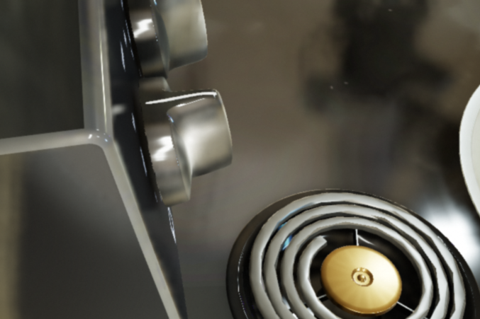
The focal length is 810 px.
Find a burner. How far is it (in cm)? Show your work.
Location: (359, 277)
Edge pixels: (250, 287), (464, 287)
Span in pixels = 464 - 250 = 214 px
True span ≈ 14.7 cm
Depth = focal length * true span / span in pixels = 810 * 14.7 / 214 = 55.6 cm
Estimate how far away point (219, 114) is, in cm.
29.7
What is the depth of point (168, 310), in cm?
28.3
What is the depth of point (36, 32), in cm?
23.6
